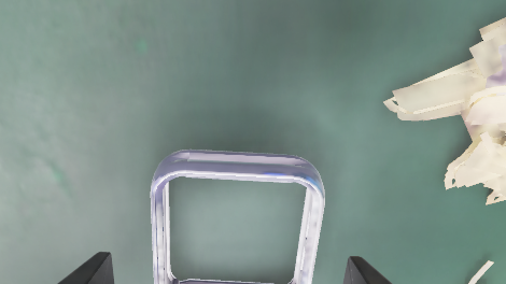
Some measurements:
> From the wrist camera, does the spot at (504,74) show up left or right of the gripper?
Right
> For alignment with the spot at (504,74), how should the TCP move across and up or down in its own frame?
Right: 59 mm and up: 47 mm
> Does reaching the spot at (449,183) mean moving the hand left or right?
Right
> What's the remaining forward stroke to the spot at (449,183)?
16 mm
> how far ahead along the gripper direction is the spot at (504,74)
12 mm
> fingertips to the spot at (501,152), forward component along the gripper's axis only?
11 mm
